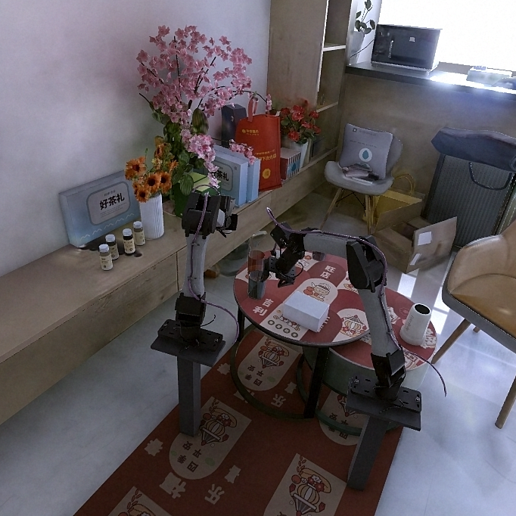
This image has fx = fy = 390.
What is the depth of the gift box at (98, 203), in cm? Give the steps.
Real size: about 24.4 cm
Edges: (90, 181), (108, 232)
Size in the image = sqrt((108 - 90)^2 + (232 - 181)^2) = 54 px
Distance from the camera = focal length * real size / size in the image = 390 * 24.4 / 54 = 176.2 cm
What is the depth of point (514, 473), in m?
1.417
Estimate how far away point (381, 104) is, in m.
2.808
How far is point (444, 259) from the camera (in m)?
2.622
